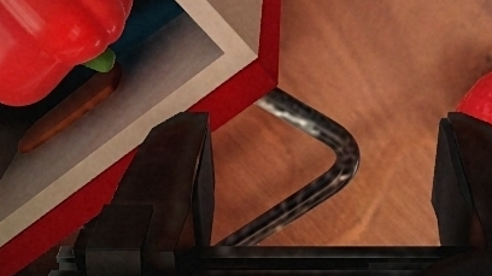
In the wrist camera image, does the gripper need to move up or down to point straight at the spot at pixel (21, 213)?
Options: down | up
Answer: down
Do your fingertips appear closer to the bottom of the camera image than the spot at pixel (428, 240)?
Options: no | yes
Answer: no
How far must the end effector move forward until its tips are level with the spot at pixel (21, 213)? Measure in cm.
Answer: 1.4 cm
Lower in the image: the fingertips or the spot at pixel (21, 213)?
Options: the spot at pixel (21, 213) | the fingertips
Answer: the spot at pixel (21, 213)
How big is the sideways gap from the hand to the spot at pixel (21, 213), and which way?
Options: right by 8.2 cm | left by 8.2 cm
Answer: left by 8.2 cm
